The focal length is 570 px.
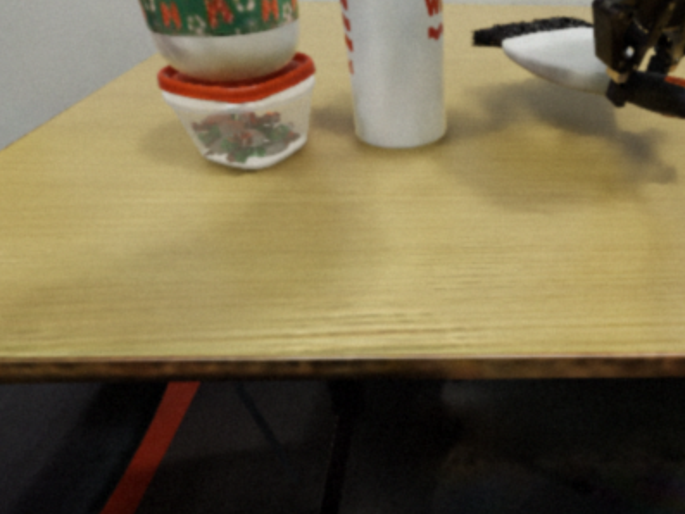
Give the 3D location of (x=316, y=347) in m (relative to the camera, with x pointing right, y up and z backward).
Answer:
(-0.008, -0.051, -0.350)

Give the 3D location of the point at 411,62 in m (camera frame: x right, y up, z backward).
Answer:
(0.066, 0.174, -0.496)

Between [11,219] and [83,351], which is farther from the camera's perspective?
[11,219]

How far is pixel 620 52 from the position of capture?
0.408m

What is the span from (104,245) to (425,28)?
301 mm

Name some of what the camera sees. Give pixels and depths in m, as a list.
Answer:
- mug [244, 30]: 0.463 m
- brush [551, 38]: 0.543 m
- clear plastic container [247, 135]: 0.514 m
- white water bottle [411, 111]: 0.522 m

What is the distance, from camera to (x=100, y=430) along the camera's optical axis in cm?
67.3

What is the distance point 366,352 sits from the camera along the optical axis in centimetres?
34.0

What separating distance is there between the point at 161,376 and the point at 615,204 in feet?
1.122

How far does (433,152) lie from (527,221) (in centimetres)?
14.6

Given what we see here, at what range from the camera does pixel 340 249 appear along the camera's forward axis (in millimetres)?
427

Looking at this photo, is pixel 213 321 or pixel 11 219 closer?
pixel 213 321

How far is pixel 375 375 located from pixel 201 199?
0.243 metres

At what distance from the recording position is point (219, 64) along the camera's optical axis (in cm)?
47.9

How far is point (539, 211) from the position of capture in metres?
0.432

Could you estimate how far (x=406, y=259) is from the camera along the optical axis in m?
0.406

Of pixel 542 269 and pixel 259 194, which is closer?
pixel 542 269

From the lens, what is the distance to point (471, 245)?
1.338 ft
